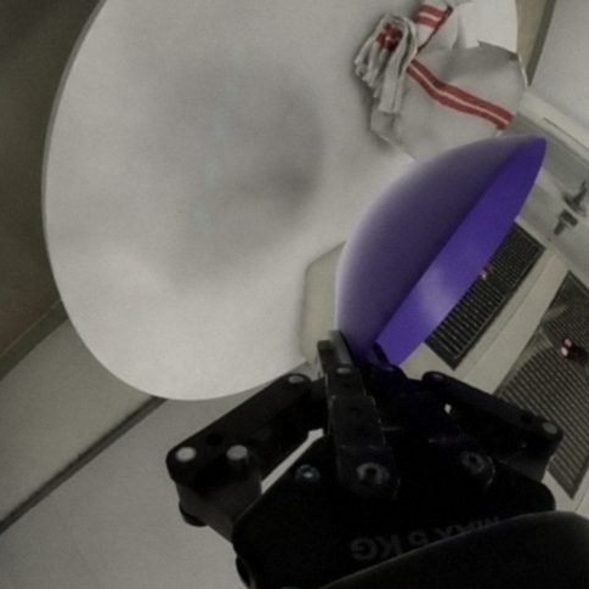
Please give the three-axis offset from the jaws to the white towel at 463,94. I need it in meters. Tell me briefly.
0.15 m to the right, 0.19 m up and 0.16 m forward from the fingertips.

